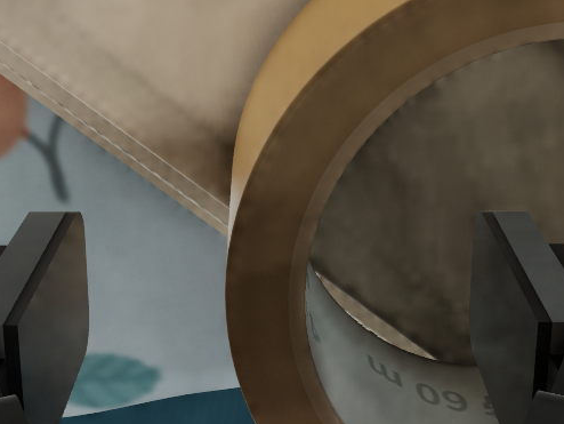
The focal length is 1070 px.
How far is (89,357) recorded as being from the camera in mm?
268

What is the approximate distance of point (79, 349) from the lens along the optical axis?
153mm

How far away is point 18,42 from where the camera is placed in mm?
189

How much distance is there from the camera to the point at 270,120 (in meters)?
0.151

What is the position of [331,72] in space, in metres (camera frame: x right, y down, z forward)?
(0.007, -0.018, 0.141)

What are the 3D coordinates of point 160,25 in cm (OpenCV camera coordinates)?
(-2.2, -3.3, 18.9)

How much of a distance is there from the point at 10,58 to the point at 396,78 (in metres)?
0.121

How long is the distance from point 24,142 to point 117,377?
6.4 centimetres

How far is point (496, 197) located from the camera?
20.2cm

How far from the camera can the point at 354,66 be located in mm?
140

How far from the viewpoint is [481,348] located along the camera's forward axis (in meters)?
0.151

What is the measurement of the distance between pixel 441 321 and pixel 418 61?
8.2 cm

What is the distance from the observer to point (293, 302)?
5.99 inches
